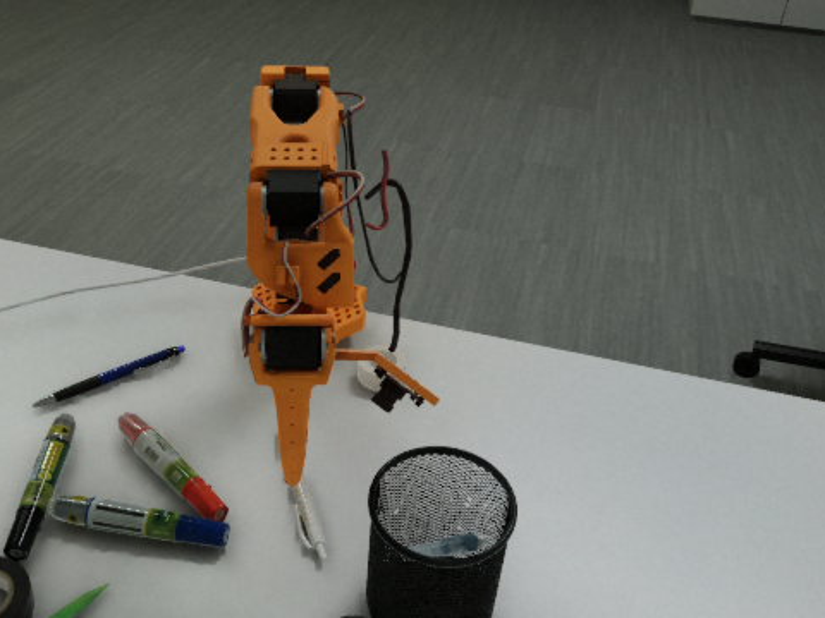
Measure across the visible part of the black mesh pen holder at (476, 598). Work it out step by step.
True span ≈ 8.4 cm
Edge pixels: (369, 532), (511, 532)
Span in the image = 511 − 369 = 142 px
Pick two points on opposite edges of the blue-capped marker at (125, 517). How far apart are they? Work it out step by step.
True span ≈ 9.7 cm
Edge pixels: (46, 503), (175, 527)
Span in the image = √((175 − 46)² + (527 − 503)²) = 131 px
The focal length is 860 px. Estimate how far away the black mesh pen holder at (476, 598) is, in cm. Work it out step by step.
Depth = focal length × true span ÷ span in the image = 860 × 8.4 ÷ 142 = 50.9 cm
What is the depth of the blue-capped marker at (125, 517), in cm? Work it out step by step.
Depth = focal length × true span ÷ span in the image = 860 × 9.7 ÷ 131 = 63.7 cm
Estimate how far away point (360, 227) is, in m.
2.40
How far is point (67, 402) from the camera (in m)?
0.72
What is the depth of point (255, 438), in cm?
69.5
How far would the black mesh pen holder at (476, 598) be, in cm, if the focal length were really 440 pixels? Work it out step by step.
Depth = focal length × true span ÷ span in the image = 440 × 8.4 ÷ 142 = 26.0 cm
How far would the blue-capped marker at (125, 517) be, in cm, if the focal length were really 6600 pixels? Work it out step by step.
Depth = focal length × true span ÷ span in the image = 6600 × 9.7 ÷ 131 = 488.7 cm
